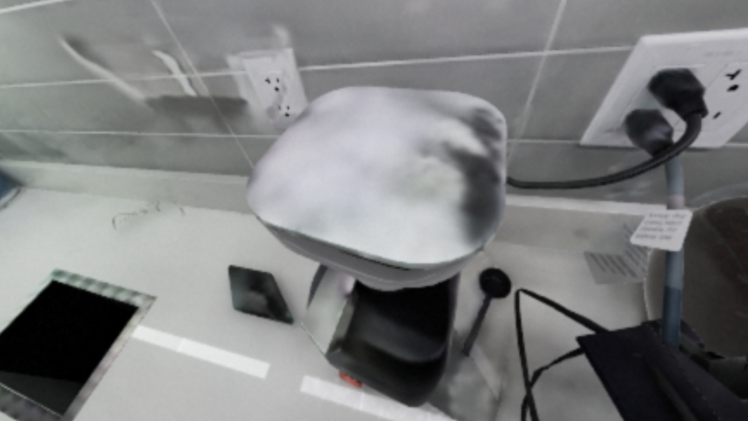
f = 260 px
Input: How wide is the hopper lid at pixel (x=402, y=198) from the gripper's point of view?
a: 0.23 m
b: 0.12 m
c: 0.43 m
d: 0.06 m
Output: b: 0.12 m
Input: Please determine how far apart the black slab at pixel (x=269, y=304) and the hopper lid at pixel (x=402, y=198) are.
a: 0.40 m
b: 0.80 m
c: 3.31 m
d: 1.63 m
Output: a: 0.40 m
